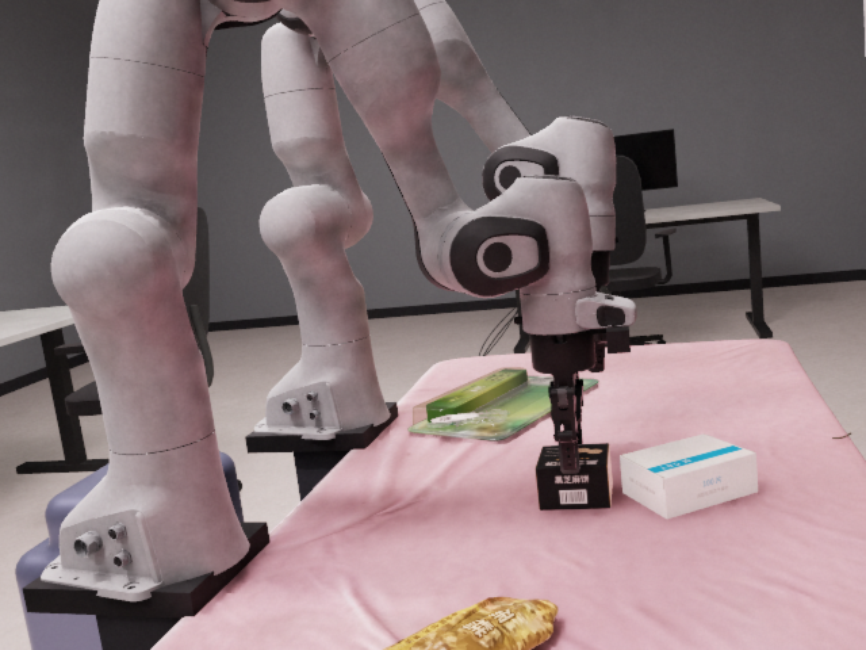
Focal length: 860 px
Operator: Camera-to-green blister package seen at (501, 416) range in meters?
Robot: Depth: 1.318 m.
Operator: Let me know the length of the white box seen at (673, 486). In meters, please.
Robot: Roughly 0.157 m.
